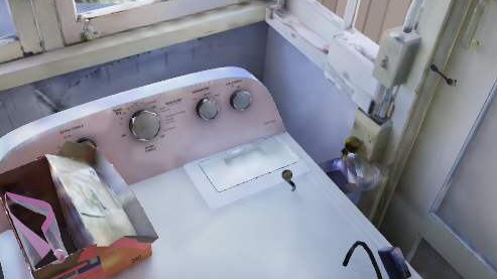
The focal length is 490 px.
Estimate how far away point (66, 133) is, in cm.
103.5
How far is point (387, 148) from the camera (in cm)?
113.6
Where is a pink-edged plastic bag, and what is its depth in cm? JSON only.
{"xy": [41, 253], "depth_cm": 74.4}
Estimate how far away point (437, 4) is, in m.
0.89
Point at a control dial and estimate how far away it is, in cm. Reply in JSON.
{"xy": [143, 128], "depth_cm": 108.4}
